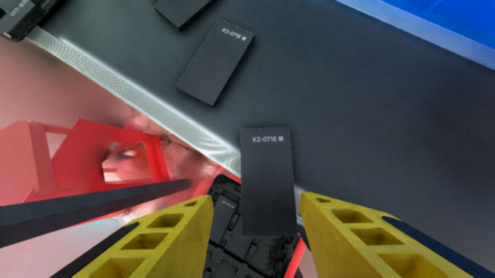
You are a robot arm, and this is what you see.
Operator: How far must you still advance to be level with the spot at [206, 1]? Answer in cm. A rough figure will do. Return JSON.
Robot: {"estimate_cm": 15}
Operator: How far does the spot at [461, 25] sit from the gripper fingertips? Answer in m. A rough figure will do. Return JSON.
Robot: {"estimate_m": 0.43}
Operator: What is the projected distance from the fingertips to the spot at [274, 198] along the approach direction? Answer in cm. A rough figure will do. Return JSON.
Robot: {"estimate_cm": 3}
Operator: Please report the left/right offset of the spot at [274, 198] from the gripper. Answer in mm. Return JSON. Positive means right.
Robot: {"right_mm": 17}
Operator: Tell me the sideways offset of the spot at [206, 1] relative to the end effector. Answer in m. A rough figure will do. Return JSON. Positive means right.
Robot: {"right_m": -0.05}
